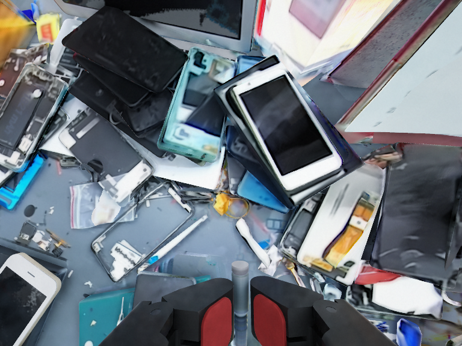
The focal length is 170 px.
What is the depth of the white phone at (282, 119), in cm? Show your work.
Physical size ≈ 15.0 cm
Opposite edges: (258, 77), (316, 178)
Size in the image = sqrt((316 - 258)^2 + (178 - 77)^2) = 116 px
Distance from the camera = focal length * physical size / size in the image = 170 * 15.0 / 116 = 22.0 cm
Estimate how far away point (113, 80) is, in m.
0.234
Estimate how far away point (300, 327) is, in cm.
11.1
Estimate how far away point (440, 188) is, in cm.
20.5
